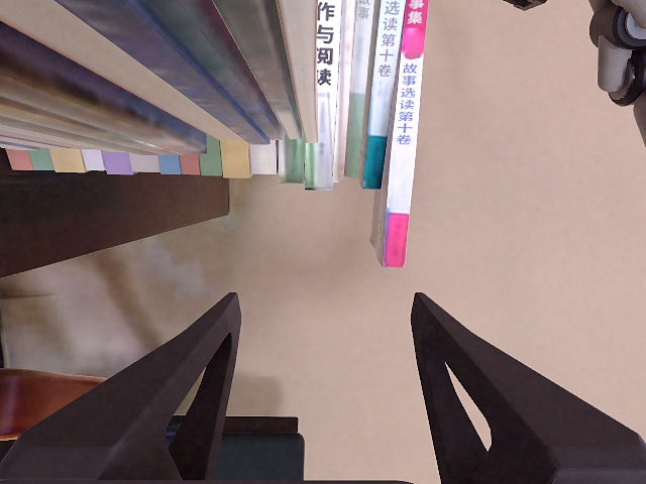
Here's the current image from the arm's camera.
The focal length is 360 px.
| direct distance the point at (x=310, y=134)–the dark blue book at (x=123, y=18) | 0.111 m. |
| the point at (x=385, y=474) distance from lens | 1.093 m. |
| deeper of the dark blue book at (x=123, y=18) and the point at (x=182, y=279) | The point at (x=182, y=279). |
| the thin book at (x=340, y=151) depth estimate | 0.278 m. |
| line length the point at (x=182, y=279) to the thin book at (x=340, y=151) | 0.841 m. |
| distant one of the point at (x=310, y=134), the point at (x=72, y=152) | The point at (x=72, y=152). |
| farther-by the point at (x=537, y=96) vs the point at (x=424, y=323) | 0.796 m. |
